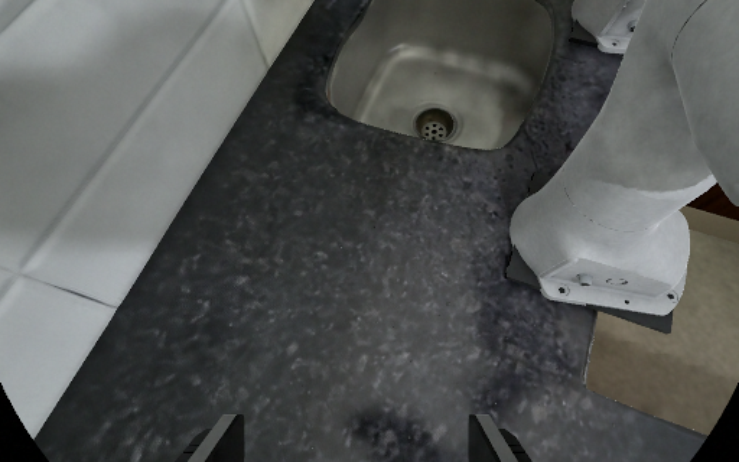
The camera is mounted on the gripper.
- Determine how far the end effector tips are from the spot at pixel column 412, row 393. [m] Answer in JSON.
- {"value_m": 0.348}
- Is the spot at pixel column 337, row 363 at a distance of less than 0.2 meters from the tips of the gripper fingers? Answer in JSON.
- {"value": false}
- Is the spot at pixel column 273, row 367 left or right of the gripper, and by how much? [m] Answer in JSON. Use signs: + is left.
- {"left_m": 0.115}
